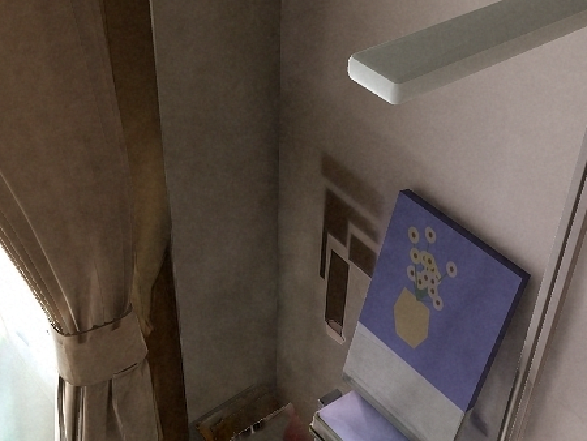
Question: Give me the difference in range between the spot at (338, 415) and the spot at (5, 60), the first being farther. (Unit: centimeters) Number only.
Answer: 24.0

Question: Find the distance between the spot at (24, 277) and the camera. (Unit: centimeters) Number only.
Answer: 106.9

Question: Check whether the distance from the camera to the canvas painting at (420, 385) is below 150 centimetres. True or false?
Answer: true

